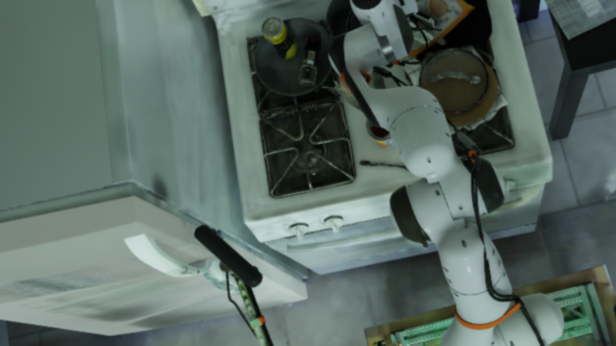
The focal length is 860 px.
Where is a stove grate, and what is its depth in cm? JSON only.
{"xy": [502, 135], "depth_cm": 201.3}
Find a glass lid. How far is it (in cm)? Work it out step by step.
Position in the image: (461, 94)
Edge pixels: (432, 55), (479, 102)
Apparent span = sqrt((479 - 432)^2 + (102 - 55)^2) = 66 px
Real span: about 16.5 cm
Depth = focal length * real span / apparent span = 860 * 16.5 / 66 = 215.0 cm
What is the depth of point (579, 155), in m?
2.905
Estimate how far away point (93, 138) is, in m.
1.557
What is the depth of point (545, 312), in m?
1.677
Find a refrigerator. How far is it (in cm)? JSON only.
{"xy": [15, 235], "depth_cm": 153.5}
